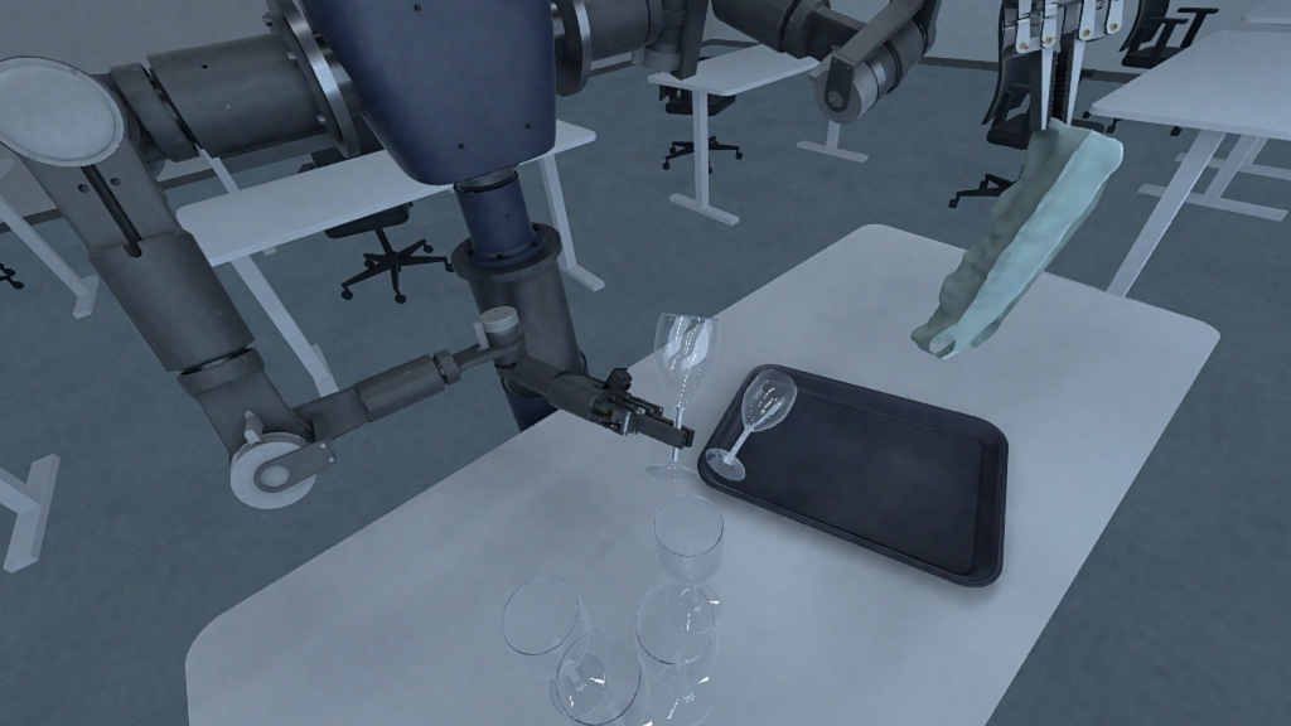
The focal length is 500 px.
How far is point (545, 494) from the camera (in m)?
0.796
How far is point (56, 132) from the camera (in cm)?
44.5
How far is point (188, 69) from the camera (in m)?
0.505
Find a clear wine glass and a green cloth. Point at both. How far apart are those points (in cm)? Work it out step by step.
Clear wine glass: pixel (686, 364), depth ≈ 57.0 cm
Green cloth: pixel (1049, 222), depth ≈ 47.8 cm
Difference across the image ≈ 36.5 cm
Depth difference = 57.0 − 47.8 = 9.2 cm
Straight-line distance = √(difference across the image² + depth difference²) = √(36.5² + 9.2²) = 37.6 cm
